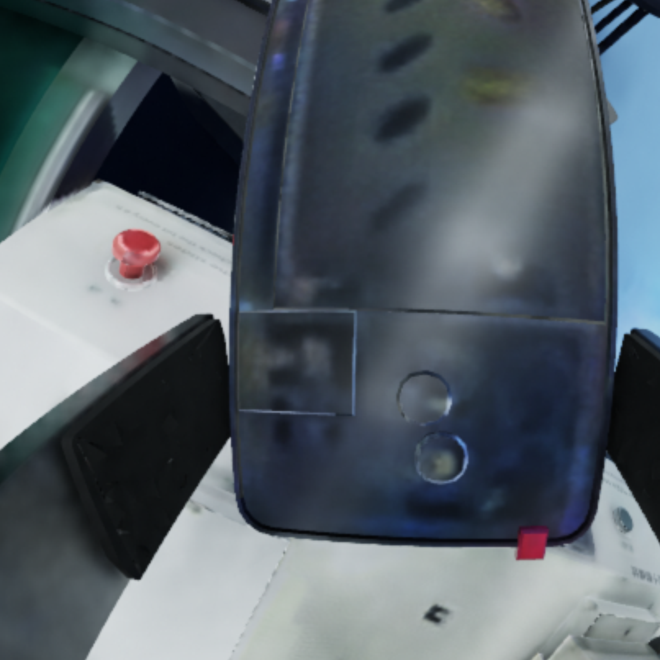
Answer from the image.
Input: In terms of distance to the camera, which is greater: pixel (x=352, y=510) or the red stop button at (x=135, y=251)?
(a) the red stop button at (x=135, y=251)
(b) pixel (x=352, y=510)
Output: a
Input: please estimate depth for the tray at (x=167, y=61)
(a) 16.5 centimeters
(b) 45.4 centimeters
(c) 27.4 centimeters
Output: a
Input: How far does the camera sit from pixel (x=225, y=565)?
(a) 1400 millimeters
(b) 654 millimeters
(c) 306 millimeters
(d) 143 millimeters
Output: d
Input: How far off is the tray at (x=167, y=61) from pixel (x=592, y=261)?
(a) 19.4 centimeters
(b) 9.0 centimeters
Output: a
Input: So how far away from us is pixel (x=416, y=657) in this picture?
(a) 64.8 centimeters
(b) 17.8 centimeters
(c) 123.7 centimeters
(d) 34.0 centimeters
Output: b
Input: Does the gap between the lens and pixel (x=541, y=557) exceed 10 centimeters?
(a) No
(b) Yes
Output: a
